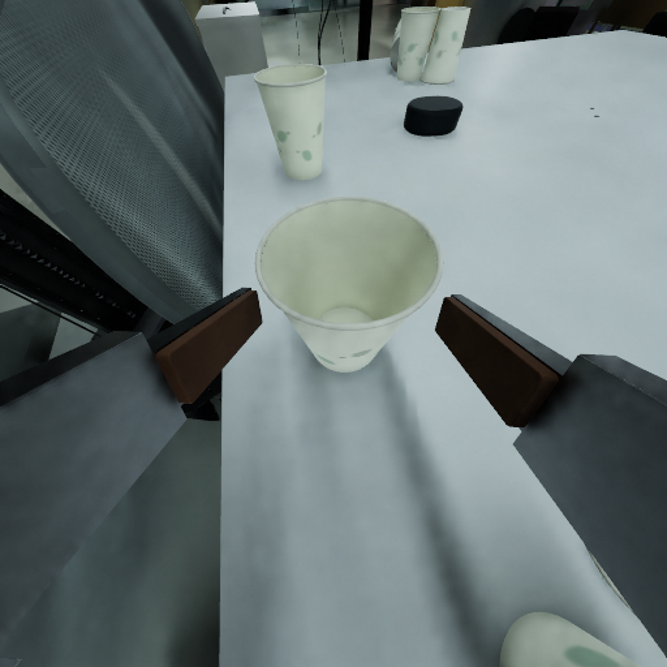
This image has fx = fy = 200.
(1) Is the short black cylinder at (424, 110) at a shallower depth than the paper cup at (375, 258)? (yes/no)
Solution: no
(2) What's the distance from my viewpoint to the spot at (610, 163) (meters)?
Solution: ~0.262 m
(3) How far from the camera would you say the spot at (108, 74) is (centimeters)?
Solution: ~17.2 cm
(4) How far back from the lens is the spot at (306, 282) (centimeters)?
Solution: ~12.6 cm
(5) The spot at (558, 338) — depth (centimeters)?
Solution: ~15.0 cm
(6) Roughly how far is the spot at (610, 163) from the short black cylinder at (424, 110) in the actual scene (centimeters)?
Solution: ~25.3 cm
